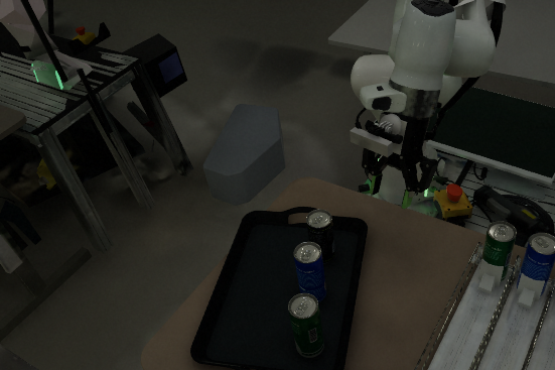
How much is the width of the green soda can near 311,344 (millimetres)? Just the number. 51
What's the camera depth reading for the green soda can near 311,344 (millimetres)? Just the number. 950
